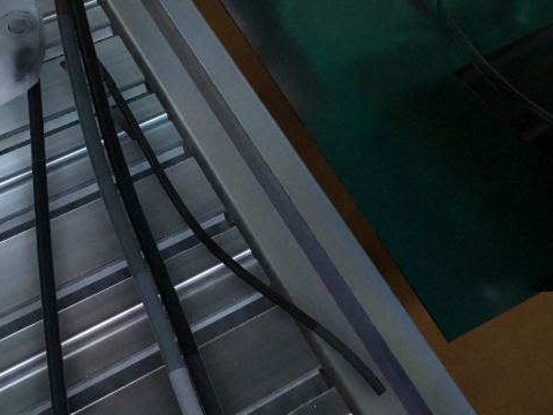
1. Identify whichever of the point at (258, 91) and the point at (142, 176) lies farther from the camera.
(A) the point at (258, 91)
(B) the point at (142, 176)
A
2. Work out which of the point at (99, 242) and the point at (177, 55) is closer to the camera.
(A) the point at (99, 242)
(B) the point at (177, 55)
A
3. Range to the point at (31, 360)?
(A) 28.0 cm
(B) 42.3 cm
A
4. depth from camera for the point at (269, 246)
(A) 49.4 cm
(B) 31.1 cm
(C) 78.5 cm
(D) 124.8 cm
B
5. Is the point at (112, 253) less than 70 cm out from the lens?
(A) Yes
(B) No
A
6. Estimate how far the point at (31, 360) lies from the point at (112, 253) in the physical scene.
(A) 5.3 cm
(B) 0.5 cm
(C) 2.4 cm
(D) 1.1 cm
A
